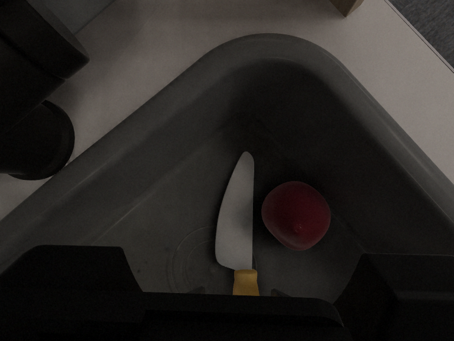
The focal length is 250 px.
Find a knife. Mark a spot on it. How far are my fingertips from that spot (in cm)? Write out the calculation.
Where the fingertips would meet: pixel (237, 293), depth ~ 14.9 cm
Knife: pixel (237, 188), depth ~ 16.6 cm
Ahead = object depth - fingertip depth = 16.6 - 14.9 = 1.7 cm
Right of the fingertips ~ 0.1 cm
Down from the fingertips ~ -6.2 cm
Total distance = sqrt(ahead**2 + right**2 + down**2) = sqrt(1.7**2 + 0.1**2 + (-6.2)**2) = 6.4 cm
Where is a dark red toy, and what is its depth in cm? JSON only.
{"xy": [282, 213], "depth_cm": 13.2}
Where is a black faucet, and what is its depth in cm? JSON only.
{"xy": [54, 57], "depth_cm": 7.0}
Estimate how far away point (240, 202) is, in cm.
16.5
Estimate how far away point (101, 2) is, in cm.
11.1
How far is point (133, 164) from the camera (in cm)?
12.2
